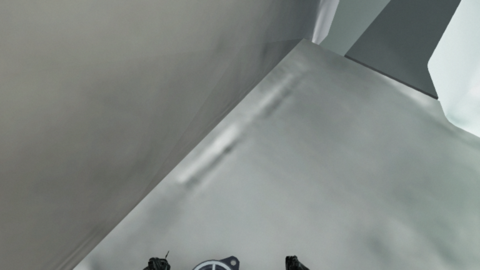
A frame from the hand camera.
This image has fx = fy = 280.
Where does point column 217, row 261 sit laterally compared with the fingertips? Answer: left by 0.4 cm
Tell the distance of the fingers tips to point column 236, row 264. Answer: 0.9 cm
Quick one: depth of point column 213, row 261? Answer: 9.7 cm
Along the direction of approach, how far does point column 217, row 261 lie ahead of the tips? Answer: 0.6 cm
Left/right offset of point column 213, row 261 with respect to the end effector? Answer: left by 0.5 cm
